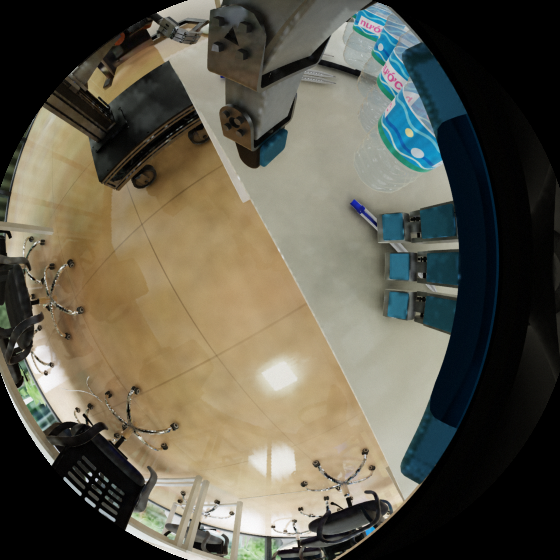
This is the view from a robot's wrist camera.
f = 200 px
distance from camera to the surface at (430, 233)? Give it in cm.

12 cm

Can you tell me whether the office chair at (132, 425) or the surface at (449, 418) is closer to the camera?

the surface at (449, 418)

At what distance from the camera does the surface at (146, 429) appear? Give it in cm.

83 cm

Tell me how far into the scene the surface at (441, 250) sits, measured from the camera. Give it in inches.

4 in

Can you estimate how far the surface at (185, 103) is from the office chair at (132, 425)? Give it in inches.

69 in

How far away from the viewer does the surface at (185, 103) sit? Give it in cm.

51 cm

